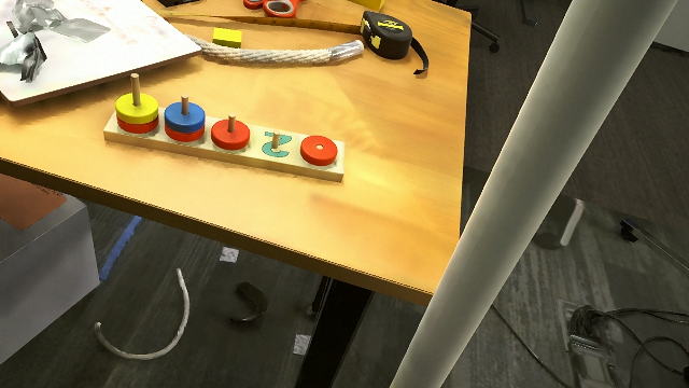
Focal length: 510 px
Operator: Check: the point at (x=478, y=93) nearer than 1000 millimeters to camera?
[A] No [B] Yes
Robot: A
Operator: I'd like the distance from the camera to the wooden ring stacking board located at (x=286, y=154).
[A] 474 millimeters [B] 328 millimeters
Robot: A
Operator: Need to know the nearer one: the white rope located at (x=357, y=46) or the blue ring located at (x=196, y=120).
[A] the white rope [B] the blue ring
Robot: B
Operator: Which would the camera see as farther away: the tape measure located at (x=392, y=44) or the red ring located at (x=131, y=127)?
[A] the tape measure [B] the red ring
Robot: A
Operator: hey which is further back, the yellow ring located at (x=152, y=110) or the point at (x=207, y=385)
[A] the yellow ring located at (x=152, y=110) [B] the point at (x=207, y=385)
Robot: B
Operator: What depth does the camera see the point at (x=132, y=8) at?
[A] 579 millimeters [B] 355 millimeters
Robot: A
